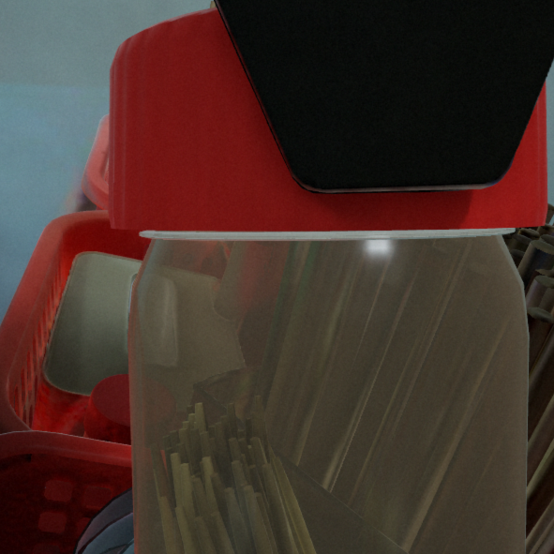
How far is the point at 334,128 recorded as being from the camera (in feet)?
0.144

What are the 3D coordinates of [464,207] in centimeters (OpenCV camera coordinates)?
(1.4, -0.5, 5.1)

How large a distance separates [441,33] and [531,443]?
0.443 ft

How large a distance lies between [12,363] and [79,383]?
0.035 m

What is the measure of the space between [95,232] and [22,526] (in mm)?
292

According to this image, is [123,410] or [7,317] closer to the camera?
[123,410]

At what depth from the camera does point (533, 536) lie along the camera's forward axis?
0.568 feet

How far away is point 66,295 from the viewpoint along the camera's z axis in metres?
0.430

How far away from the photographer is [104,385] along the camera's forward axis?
32.9 centimetres

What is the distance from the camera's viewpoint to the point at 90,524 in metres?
0.190

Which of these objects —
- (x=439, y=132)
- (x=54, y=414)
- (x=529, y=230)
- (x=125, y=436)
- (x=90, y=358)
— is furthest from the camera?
(x=90, y=358)

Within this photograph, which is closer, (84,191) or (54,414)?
(54,414)

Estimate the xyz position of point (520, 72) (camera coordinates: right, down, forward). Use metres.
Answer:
(0.015, -0.013, 0.043)

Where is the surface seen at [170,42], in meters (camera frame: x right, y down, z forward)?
(-0.008, -0.018, 0.052)

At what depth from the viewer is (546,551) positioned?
0.530ft

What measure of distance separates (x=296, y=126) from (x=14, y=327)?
0.350m

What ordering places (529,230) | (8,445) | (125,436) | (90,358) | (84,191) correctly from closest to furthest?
(529,230), (8,445), (125,436), (90,358), (84,191)

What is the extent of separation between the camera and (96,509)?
28.2 centimetres

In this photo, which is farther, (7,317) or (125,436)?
(7,317)

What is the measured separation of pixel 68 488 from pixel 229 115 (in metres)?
0.296

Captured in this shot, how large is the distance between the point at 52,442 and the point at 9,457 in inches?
0.65

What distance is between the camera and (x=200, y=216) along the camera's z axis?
0.052m

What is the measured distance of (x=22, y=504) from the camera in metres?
0.276
